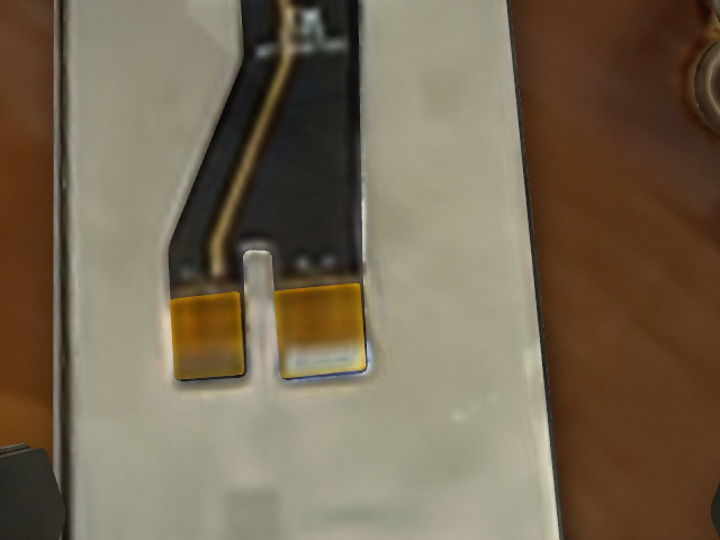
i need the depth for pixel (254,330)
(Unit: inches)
Around 5 in
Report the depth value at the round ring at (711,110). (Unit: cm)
Around 13 cm
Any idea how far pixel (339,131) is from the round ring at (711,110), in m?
Around 0.06 m
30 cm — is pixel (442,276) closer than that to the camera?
Yes
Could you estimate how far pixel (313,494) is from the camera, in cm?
Around 12 cm
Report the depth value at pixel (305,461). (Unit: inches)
Around 5 in
